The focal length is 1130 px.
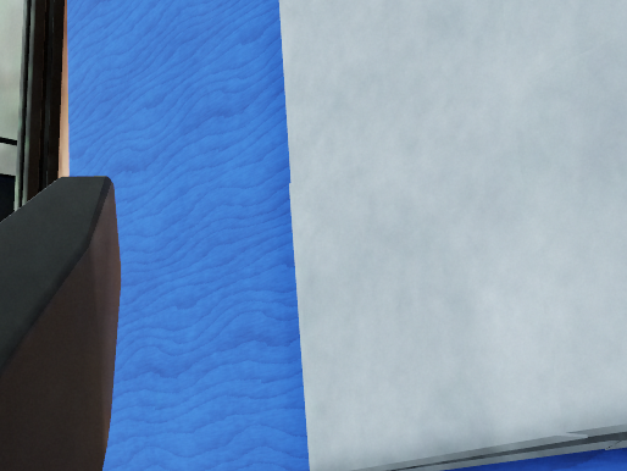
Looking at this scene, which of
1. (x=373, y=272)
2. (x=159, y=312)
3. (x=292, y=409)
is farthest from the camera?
(x=159, y=312)

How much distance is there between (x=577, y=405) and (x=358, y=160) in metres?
0.092

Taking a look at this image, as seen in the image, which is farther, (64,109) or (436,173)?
(64,109)

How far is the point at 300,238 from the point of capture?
305mm

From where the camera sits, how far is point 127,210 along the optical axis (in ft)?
1.391

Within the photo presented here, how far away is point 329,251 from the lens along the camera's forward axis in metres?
0.294

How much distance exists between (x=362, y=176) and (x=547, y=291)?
69mm

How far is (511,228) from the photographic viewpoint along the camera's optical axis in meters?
0.243

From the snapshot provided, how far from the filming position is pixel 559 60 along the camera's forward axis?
0.778ft

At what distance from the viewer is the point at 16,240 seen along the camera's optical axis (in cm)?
7.5

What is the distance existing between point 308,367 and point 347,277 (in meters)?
0.028

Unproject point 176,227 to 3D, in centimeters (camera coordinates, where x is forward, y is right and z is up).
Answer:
(39.3, -4.8, 0.3)

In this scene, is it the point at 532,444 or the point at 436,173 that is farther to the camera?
the point at 436,173

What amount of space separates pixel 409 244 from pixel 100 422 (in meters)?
0.192

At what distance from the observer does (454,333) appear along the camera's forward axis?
0.254 meters

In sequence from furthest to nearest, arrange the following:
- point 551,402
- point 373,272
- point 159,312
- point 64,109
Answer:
point 64,109, point 159,312, point 373,272, point 551,402

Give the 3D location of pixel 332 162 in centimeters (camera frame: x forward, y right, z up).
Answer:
(29.7, 0.5, 1.9)

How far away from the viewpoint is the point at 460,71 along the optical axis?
0.261 m

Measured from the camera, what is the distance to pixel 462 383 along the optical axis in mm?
250

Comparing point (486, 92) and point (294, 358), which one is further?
point (294, 358)

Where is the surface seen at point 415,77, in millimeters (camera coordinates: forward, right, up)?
(274, 25, 38)

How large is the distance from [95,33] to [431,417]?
270 millimetres

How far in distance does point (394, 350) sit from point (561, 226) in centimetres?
5.7
